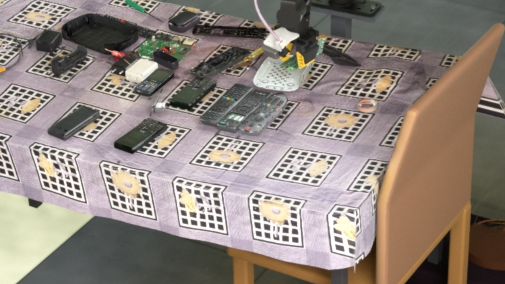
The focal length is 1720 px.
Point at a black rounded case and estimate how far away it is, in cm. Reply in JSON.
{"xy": [183, 21], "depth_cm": 438.9}
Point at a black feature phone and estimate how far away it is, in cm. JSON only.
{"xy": [188, 98], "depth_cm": 406.9}
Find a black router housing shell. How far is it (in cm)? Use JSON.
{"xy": [94, 38], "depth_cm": 435.7}
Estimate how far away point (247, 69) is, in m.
4.217
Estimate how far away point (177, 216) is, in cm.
383.0
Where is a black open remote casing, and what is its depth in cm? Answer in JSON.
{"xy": [211, 67], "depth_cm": 420.0}
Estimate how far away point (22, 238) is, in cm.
485.5
